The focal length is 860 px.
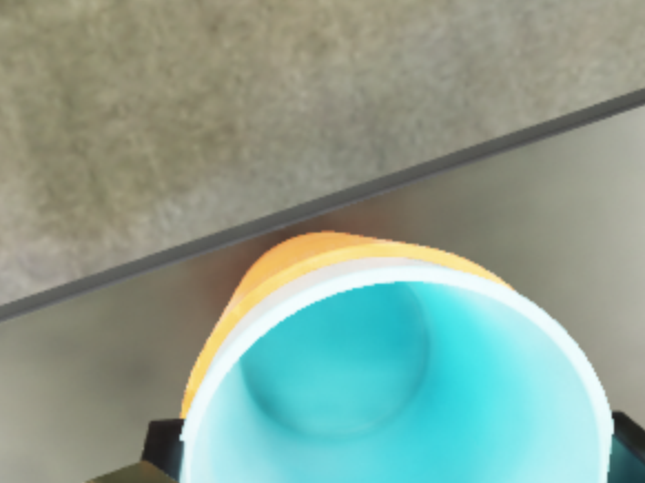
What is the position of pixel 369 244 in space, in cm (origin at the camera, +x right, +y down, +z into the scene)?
(0.9, 0.1, 16.3)

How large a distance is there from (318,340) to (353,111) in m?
0.765

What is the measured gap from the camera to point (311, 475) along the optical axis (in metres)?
0.214

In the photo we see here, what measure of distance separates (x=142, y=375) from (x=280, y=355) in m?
0.047

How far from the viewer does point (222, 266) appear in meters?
0.245

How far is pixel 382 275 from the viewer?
143 millimetres

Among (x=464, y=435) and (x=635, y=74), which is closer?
(x=464, y=435)

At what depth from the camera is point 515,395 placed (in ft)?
0.610

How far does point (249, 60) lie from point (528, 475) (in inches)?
32.20

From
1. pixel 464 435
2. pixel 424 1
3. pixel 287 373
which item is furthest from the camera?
pixel 424 1

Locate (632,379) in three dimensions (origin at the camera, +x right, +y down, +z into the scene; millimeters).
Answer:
(94, 42, 267)

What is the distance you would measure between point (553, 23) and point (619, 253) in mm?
782

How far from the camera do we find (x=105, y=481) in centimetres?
10.7

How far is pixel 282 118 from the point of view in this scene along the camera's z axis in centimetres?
96.5

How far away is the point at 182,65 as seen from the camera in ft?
3.087

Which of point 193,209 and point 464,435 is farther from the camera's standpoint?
point 193,209

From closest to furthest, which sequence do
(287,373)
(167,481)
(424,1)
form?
(167,481) → (287,373) → (424,1)

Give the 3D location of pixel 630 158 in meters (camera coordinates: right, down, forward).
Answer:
(0.087, -0.023, 0.254)

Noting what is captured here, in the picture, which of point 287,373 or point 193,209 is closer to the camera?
point 287,373

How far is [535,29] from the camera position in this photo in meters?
0.983

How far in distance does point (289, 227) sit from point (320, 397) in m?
0.049

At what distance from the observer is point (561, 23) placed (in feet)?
3.234

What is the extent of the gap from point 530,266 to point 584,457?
0.102 metres
